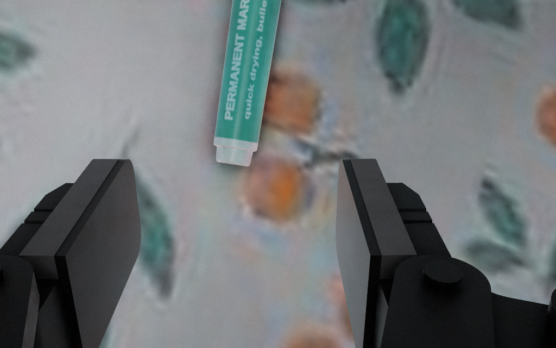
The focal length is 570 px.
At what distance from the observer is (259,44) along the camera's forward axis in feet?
0.598

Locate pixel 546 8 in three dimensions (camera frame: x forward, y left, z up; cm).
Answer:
(20.2, -9.5, 5.8)

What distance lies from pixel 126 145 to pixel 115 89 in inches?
0.77

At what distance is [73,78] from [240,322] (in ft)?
0.333

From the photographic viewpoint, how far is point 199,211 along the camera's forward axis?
19.7 cm

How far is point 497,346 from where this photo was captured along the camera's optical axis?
0.228 ft

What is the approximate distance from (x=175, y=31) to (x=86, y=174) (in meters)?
0.103

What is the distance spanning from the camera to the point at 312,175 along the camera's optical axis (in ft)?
0.652

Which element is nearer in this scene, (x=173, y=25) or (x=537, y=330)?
(x=537, y=330)

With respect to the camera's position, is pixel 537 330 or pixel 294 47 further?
pixel 294 47

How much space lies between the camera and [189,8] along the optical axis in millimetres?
195

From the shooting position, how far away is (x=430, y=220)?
97mm

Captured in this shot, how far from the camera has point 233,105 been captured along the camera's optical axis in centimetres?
18.2

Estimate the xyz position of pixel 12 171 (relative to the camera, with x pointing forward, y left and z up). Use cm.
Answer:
(19.3, 9.0, 0.1)

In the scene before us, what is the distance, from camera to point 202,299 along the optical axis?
197 mm

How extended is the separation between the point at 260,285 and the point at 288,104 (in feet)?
0.208

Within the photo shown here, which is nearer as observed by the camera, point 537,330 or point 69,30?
point 537,330
